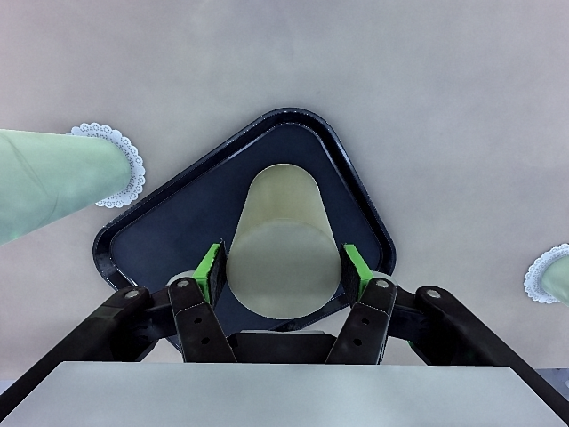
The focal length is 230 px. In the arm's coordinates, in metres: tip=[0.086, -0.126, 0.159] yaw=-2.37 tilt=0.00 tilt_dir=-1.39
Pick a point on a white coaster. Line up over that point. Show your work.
White coaster: at (531, 283)
Going straight down, the gripper lands at: (283, 201)
Error right in the picture ≈ 0.352 m
Error up in the picture ≈ -0.122 m
Picture right, in the arm's axes = (cos(yaw), sin(yaw)) = (cos(-2.37), sin(-2.37)) = (-0.717, -0.697)
Picture up, in the arm's axes = (-sin(yaw), cos(yaw)) = (0.697, -0.717)
Move = error right × picture right + error up × picture up = 0.352 × (-0.717, -0.697) + (-0.122) × (0.697, -0.717) = (-0.337, -0.158) m
Goal = tip + move = (0.086, -0.126) + (-0.337, -0.158) = (-0.251, -0.284) m
Length of the move = √((-0.337)² + (-0.158)²) = 0.372 m
Lined up before moving (within 0.02 m)? 0.372 ≥ 0.02, so no
